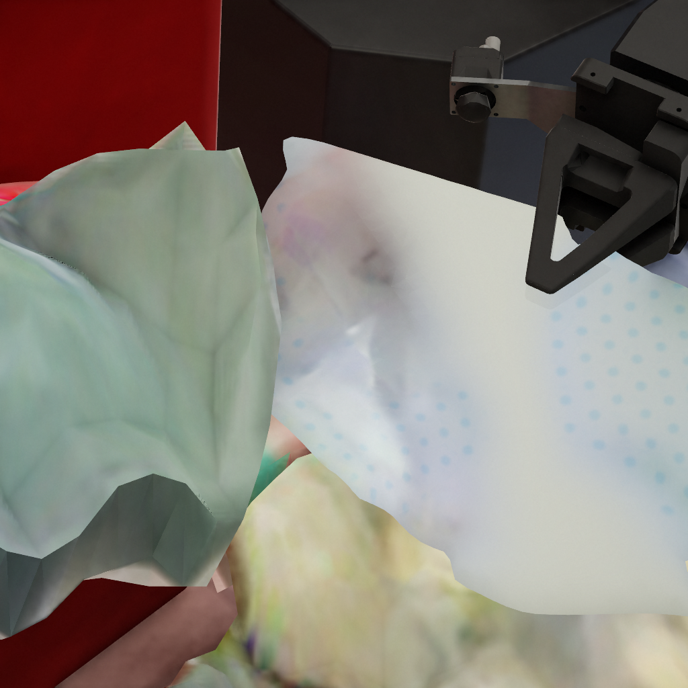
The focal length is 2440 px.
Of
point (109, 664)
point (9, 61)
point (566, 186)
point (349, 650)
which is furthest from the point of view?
point (109, 664)

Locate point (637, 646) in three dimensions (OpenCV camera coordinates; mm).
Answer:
(133, 137, 1104)

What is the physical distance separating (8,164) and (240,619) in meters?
0.235

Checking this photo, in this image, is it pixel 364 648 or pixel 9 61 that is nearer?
pixel 9 61

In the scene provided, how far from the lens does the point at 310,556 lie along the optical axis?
1.103m

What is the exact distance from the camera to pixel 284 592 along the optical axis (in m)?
1.098

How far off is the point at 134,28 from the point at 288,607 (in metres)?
0.268

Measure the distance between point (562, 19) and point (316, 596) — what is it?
38.0 centimetres

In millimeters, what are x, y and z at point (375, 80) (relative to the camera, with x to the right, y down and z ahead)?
(17, -139, 1294)

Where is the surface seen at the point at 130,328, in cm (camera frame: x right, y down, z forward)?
(-8.0, -0.6, 91.6)

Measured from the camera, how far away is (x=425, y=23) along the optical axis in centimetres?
130.1

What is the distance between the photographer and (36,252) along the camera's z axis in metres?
0.906

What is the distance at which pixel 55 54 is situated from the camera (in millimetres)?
1003

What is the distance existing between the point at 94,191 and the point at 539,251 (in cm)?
28.1

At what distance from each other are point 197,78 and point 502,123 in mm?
272

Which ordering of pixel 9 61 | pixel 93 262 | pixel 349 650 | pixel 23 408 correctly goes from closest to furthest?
1. pixel 23 408
2. pixel 93 262
3. pixel 9 61
4. pixel 349 650

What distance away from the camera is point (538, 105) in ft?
3.944

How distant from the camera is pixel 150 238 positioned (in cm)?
93.2

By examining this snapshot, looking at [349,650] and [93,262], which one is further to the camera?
[349,650]

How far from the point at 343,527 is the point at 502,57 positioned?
258 millimetres

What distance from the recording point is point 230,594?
1.335 metres

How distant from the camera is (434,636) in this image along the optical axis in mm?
1106

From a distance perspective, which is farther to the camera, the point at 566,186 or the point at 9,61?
the point at 566,186
